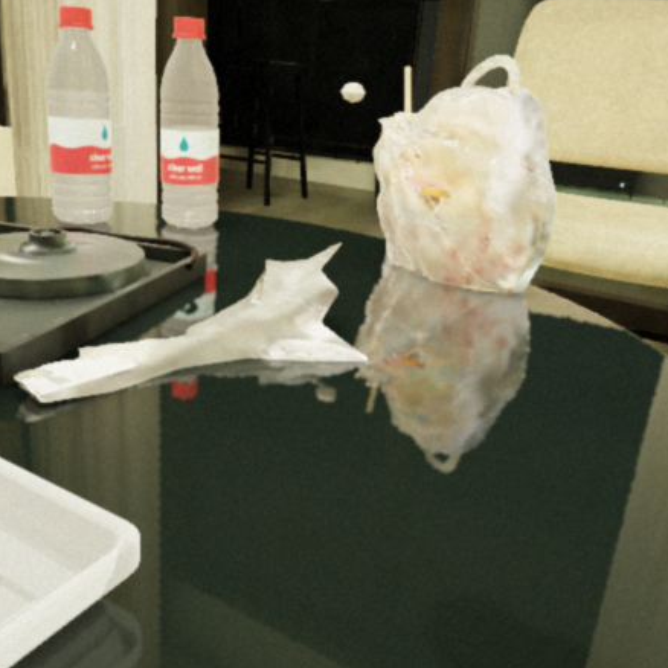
Of the crumpled white wrapper @ [279, 310] and the water bottle @ [84, 191], nearest the camera position is the crumpled white wrapper.
The white plastic bag @ [481, 197] sits 54.3 cm from the camera.
The estimated depth of the spot at [215, 629] from the camera is 20.6 cm.
In this image, the depth of the spot at [244, 563] is roughly 23.5 cm.
Of the spot at [125, 651] and the spot at [411, 557], the one in front from the camera's view is the spot at [125, 651].
In this photo, of the spot at [31, 290] and the spot at [479, 205], the more distant one is the spot at [479, 205].
A straight line from the crumpled white wrapper @ [279, 310] to the water bottle @ [84, 191] would be 35.8 cm long.
The range from the camera to the spot at [439, 301] is 54.6 cm.
